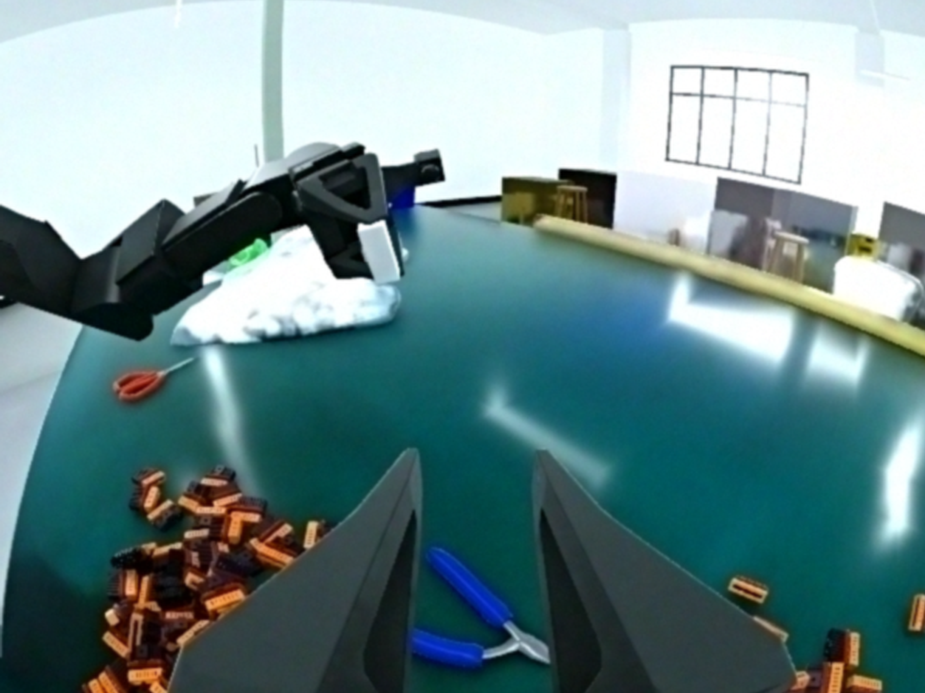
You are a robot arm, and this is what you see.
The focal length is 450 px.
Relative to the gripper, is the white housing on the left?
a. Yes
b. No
a.

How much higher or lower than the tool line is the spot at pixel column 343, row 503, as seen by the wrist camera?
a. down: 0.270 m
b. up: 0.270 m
a.

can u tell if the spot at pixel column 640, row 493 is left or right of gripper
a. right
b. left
a.

